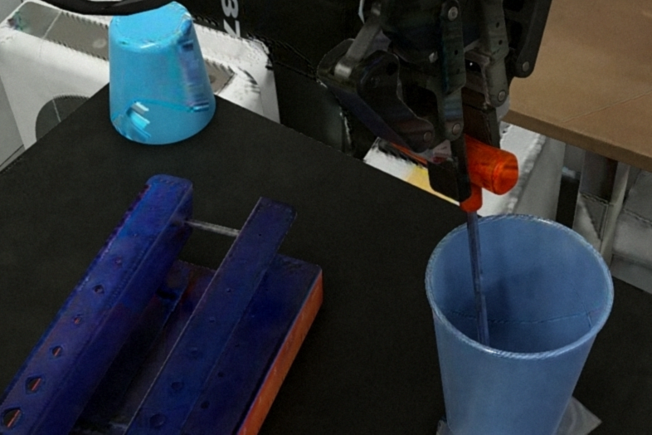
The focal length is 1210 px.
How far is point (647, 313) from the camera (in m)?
0.74
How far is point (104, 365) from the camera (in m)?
0.67
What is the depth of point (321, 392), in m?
0.70
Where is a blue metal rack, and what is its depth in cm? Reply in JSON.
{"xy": [163, 308], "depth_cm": 74.8}
